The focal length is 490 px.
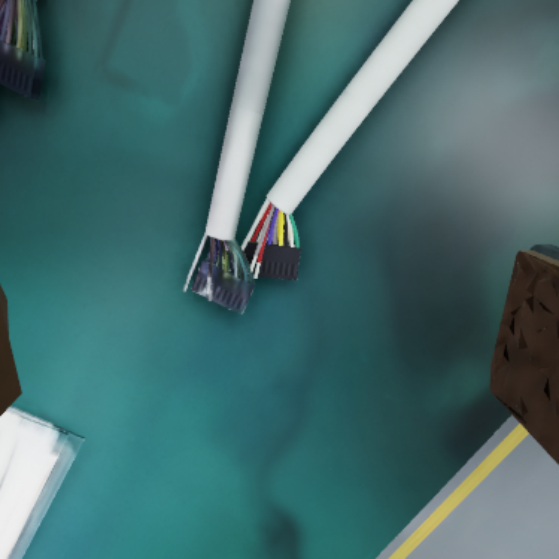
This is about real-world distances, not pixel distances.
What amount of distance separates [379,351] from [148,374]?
0.11 m

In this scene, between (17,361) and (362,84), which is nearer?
(362,84)

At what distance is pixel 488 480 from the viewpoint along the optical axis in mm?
1144

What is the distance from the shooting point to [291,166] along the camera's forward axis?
20.1 cm

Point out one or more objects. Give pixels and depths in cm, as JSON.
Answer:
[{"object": "white cable", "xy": [397, 57], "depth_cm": 19.0}]

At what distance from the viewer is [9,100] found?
0.20m

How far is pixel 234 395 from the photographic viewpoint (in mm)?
238

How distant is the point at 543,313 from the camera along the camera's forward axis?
0.07 meters

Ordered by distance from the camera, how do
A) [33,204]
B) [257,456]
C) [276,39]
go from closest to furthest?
[276,39], [33,204], [257,456]

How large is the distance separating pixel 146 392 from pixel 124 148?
0.373ft

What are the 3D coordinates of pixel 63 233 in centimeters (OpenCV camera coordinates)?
(-9.5, -1.9, 21.4)

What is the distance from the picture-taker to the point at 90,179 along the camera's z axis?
0.683 ft

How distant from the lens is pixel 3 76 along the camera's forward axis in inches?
7.43

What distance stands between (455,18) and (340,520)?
0.790 feet

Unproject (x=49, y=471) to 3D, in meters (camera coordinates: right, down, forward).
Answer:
(-0.124, 0.104, 0.243)

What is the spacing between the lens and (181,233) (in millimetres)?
215

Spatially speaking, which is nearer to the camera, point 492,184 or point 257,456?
point 492,184

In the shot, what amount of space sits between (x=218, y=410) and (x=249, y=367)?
0.097 ft
